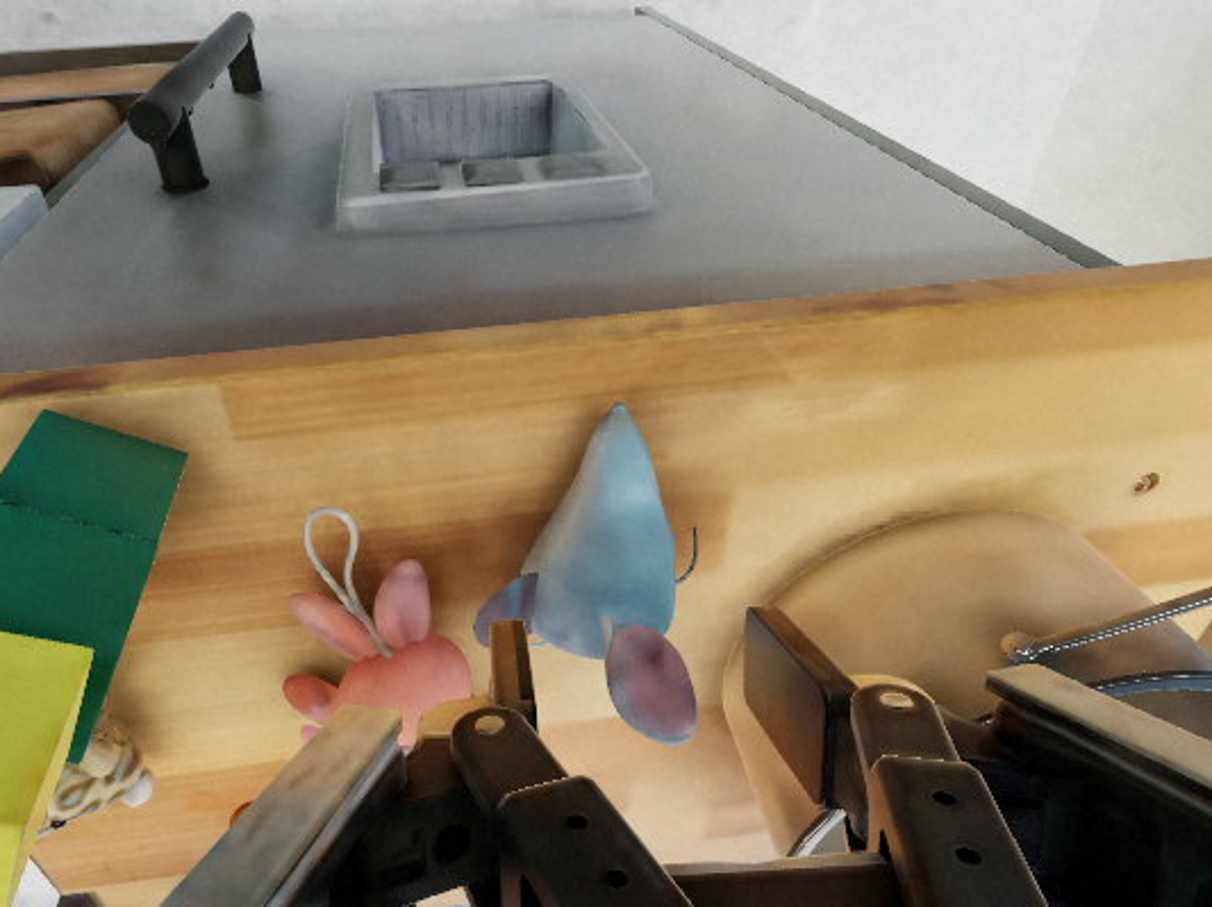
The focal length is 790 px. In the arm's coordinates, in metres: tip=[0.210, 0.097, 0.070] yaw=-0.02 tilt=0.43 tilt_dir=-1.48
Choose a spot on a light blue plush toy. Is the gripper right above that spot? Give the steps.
Light blue plush toy: pixel (606, 608)
Going straight down, the gripper lands at: (618, 598)
Error right in the picture ≈ -0.003 m
Error up in the picture ≈ -0.002 m
Picture right, in the arm's axes = (cos(yaw), sin(yaw)) = (cos(-0.02), sin(-0.02)) = (1.000, -0.020)
Picture up, in the arm's axes = (-sin(yaw), cos(yaw)) = (0.020, 1.000)
Move = error right · picture right + error up · picture up = -0.003 · (1.000, -0.020) + (-0.002) · (0.020, 1.000) = (-0.003, -0.002) m
Goal = tip + move = (0.210, 0.097) + (-0.003, -0.002) = (0.207, 0.095) m
Length of the move = √((-0.003)² + (-0.002)²) = 0.004 m
Lined up (within 0.02 m)? 0.004 < 0.02, so yes
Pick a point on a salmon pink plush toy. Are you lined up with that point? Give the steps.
Salmon pink plush toy: pixel (414, 678)
Going straight down, the gripper lands at: (618, 598)
Error right in the picture ≈ -0.047 m
Error up in the picture ≈ -0.024 m
Picture right, in the arm's axes = (cos(yaw), sin(yaw)) = (cos(-0.02), sin(-0.02)) = (1.000, -0.020)
Picture up, in the arm's axes = (-sin(yaw), cos(yaw)) = (0.020, 1.000)
Move = error right · picture right + error up · picture up = -0.047 · (1.000, -0.020) + (-0.024) · (0.020, 1.000) = (-0.047, -0.023) m
Goal = tip + move = (0.210, 0.097) + (-0.047, -0.023) = (0.163, 0.074) m
Length of the move = √((-0.047)² + (-0.023)²) = 0.052 m
Lined up (within 0.02 m)? 0.052 ≥ 0.02, so no
